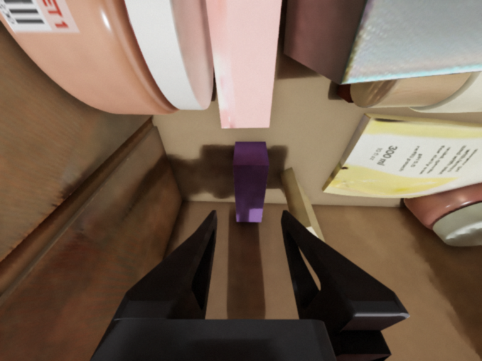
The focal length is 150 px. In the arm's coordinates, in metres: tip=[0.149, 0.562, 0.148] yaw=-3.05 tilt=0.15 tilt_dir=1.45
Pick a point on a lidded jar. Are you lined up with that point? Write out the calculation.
Lidded jar: pixel (459, 198)
Going straight down, the gripper lands at: (249, 174)
Error right in the picture ~ 0.258 m
Error up in the picture ~ -0.035 m
Picture right, in the arm's axes = (cos(yaw), sin(yaw)) = (cos(-3.05), sin(-3.05)) = (-0.996, -0.091)
Picture up, in the arm's axes = (-sin(yaw), cos(yaw)) = (0.091, -0.996)
Move = error right * picture right + error up * picture up = 0.258 * (-0.996, -0.091) + (-0.035) * (0.091, -0.996) = (-0.260, 0.011) m
Target = tip + move = (0.149, 0.562) + (-0.260, 0.011) = (-0.111, 0.573) m
Distance to move = sqrt((-0.260)**2 + 0.011**2) = 0.260 m
Lined up (within 0.02 m)? 0.260 >= 0.02, so no
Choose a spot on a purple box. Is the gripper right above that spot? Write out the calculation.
Purple box: pixel (249, 192)
Going straight down, the gripper lands at: (249, 174)
Error right in the picture ~ 0.002 m
Error up in the picture ~ -0.029 m
Picture right, in the arm's axes = (cos(yaw), sin(yaw)) = (cos(-3.05), sin(-3.05)) = (-0.996, -0.091)
Picture up, in the arm's axes = (-sin(yaw), cos(yaw)) = (0.091, -0.996)
Move = error right * picture right + error up * picture up = 0.002 * (-0.996, -0.091) + (-0.029) * (0.091, -0.996) = (-0.005, 0.029) m
Target = tip + move = (0.149, 0.562) + (-0.005, 0.029) = (0.144, 0.591) m
Distance to move = sqrt((-0.005)**2 + 0.029**2) = 0.029 m
Lined up (within 0.02 m)? 0.029 >= 0.02, so no
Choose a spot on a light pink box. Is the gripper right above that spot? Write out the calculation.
Light pink box: pixel (236, 23)
Going straight down, the gripper lands at: (249, 174)
Error right in the picture ~ -0.012 m
Error up in the picture ~ 0.115 m
Picture right, in the arm's axes = (cos(yaw), sin(yaw)) = (cos(-3.05), sin(-3.05)) = (-0.996, -0.091)
Picture up, in the arm's axes = (-sin(yaw), cos(yaw)) = (0.091, -0.996)
Move = error right * picture right + error up * picture up = -0.012 * (-0.996, -0.091) + 0.115 * (0.091, -0.996) = (0.022, -0.113) m
Target = tip + move = (0.149, 0.562) + (0.022, -0.113) = (0.171, 0.449) m
Distance to move = sqrt(0.022**2 + (-0.113)**2) = 0.115 m
Lined up (within 0.02 m)? 0.115 >= 0.02, so no
